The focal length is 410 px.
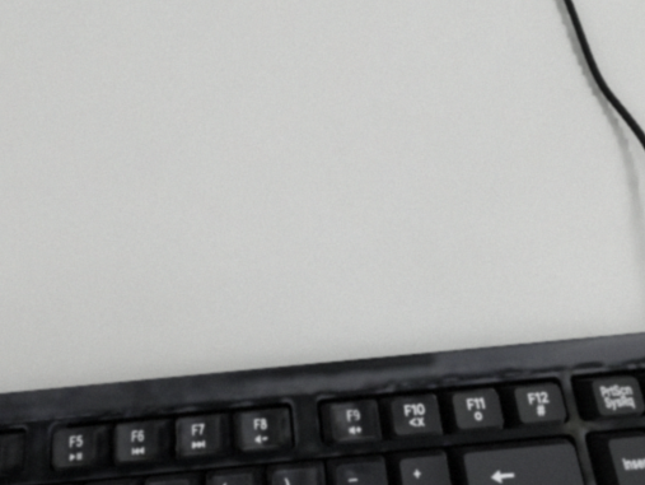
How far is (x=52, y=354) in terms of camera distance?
5.86 inches

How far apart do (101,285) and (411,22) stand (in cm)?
19.3

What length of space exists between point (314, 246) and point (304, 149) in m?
0.047

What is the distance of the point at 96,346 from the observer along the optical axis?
0.151 m

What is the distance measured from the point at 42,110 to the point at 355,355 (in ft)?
0.605

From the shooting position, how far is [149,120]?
0.191 metres

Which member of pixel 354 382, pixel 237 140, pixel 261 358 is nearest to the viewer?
pixel 354 382

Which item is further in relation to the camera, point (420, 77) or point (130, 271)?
point (420, 77)

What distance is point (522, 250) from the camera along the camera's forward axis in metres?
0.176

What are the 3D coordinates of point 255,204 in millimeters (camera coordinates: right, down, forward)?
(-30, -16, 178)

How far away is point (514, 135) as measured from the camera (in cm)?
19.6

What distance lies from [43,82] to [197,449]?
19.0 cm

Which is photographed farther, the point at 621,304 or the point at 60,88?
the point at 60,88

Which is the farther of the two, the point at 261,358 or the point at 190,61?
the point at 190,61

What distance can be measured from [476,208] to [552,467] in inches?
3.95

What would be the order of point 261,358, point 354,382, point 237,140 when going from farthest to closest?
point 237,140 > point 261,358 > point 354,382

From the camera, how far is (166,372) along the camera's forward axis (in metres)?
0.149

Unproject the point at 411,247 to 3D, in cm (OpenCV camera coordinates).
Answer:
(3.6, 0.3, 17.4)

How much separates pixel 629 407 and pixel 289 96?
0.576 feet

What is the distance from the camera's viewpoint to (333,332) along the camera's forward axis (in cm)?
15.8

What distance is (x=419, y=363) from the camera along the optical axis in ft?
0.432

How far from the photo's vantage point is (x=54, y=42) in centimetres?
20.6

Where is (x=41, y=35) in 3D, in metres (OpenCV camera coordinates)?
(-0.144, -0.105, 0.207)
